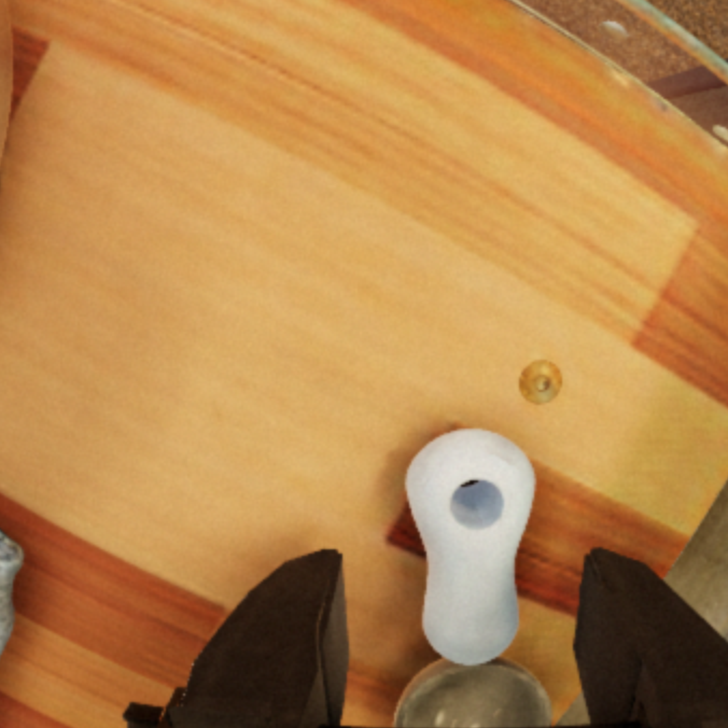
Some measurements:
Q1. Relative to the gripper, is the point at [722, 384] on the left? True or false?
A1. False

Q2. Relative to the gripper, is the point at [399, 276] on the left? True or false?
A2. True

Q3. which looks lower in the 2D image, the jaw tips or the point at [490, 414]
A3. The jaw tips

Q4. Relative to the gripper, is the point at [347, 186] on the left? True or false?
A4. True

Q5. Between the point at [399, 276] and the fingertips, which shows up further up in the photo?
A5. The point at [399, 276]

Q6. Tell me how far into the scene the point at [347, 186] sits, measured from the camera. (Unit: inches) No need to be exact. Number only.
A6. 4

